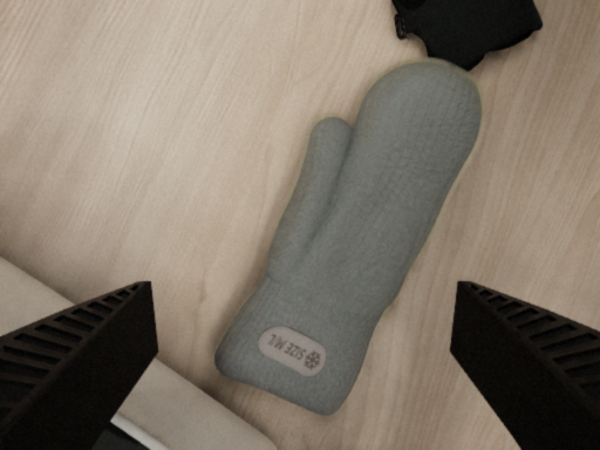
the grey mitten near [346, 265] distance to camera: 20.6 cm.
the point at [597, 102] range from camera: 26.7 cm.
more distant: the point at [421, 436] or the point at [22, 406]: The point at [421, 436].
Euclidean the point at [268, 386]–the grey mitten near [346, 265]: 8.0 cm.
